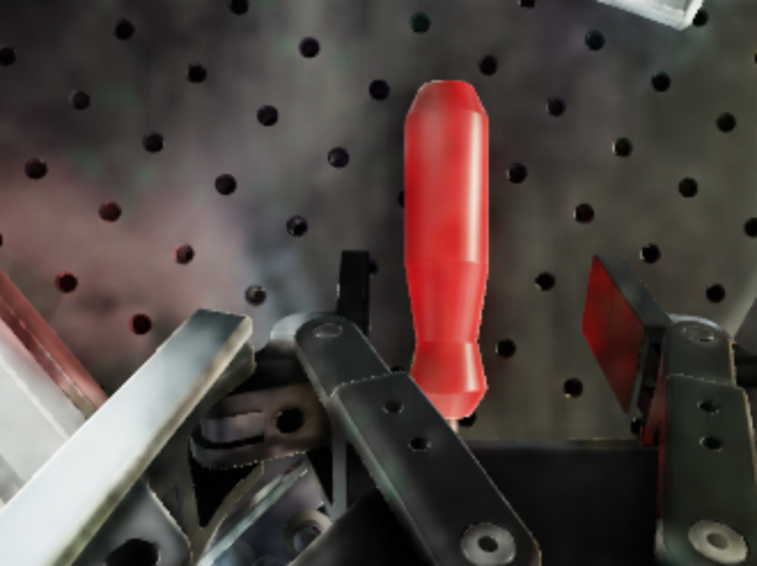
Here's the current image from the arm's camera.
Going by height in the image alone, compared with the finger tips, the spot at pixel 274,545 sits lower.
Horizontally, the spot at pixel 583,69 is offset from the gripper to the right.
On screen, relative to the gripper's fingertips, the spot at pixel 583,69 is higher.
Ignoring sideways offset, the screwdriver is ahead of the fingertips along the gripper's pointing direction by 2.8 cm.
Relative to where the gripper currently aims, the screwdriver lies 0.0 cm left and 0.8 cm up.
